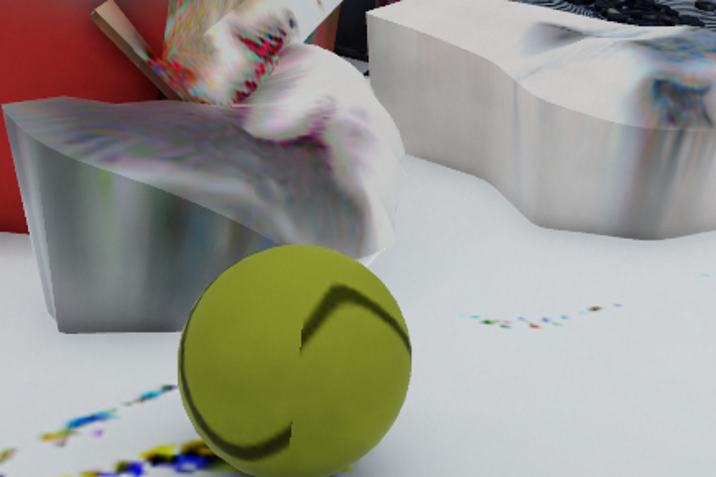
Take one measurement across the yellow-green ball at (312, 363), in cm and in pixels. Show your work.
Actual size: about 6.9 cm
Edge pixels: (178, 363), (411, 363)
Size in pixels = 411 - 178 = 233 px
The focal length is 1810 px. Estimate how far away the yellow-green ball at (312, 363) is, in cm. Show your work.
Distance = focal length * actual size / size in pixels = 1810 * 6.9 / 233 = 53.6 cm
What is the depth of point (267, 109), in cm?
74.8
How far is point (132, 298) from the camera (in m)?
0.640
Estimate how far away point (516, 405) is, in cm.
63.6
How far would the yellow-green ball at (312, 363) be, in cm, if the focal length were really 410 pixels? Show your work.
Distance = focal length * actual size / size in pixels = 410 * 6.9 / 233 = 12.1 cm
